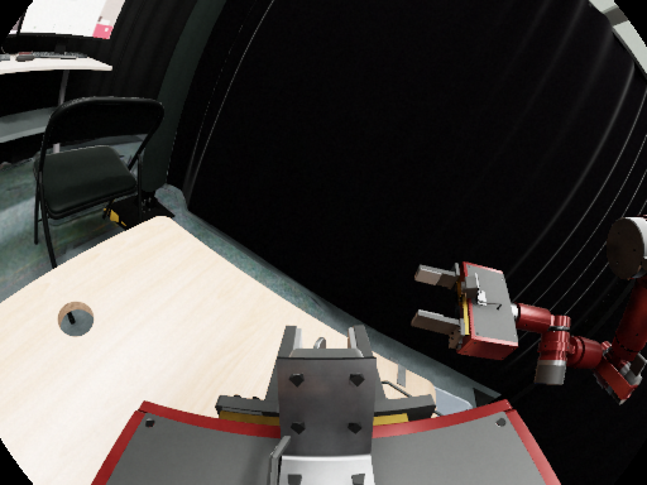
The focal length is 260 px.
Q1. What's the depth of the folding chair at x=67, y=172 in this frame, in meters? No need to be exact.
A1. 0.59

Q2. What's the distance to the surface at x=540, y=317 from the camera position, in meters? No need to be exact.
A2. 0.31

Q3. what depth is the surface at x=568, y=364 at
Measure in meters. No need to be exact.
A3. 0.28

Q4. Please verify whether the lens is less than 0.7 m from the surface at x=221, y=115. (yes/no)
A4. no

Q5. What is the depth value of the surface at x=288, y=97, in meters? No need to be exact.
A5. 0.92

